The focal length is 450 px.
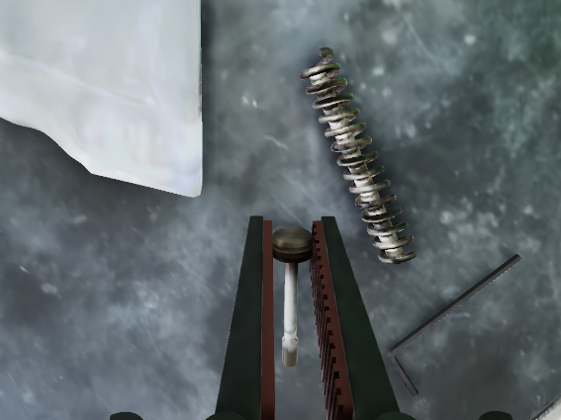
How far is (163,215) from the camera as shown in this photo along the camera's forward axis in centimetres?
20.2

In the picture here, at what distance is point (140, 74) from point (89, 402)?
0.154 metres

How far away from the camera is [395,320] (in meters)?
0.211

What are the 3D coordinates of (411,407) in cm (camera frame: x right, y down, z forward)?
(6.3, 9.5, 21.6)

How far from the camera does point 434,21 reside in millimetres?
195

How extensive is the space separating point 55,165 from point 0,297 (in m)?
0.068

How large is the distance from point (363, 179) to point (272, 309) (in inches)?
3.57

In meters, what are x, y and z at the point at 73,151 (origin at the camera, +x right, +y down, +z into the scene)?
(-0.082, -0.023, 0.176)

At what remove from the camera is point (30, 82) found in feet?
0.579

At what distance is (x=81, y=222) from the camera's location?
0.201 metres

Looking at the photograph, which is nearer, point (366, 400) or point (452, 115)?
point (366, 400)

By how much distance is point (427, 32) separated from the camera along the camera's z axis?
0.196 metres

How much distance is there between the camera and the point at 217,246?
8.04 inches

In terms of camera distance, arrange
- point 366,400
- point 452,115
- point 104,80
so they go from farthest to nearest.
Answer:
point 452,115 > point 104,80 > point 366,400

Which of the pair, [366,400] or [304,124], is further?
[304,124]

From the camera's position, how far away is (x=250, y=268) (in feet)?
0.422

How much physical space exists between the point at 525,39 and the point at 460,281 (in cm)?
11.0
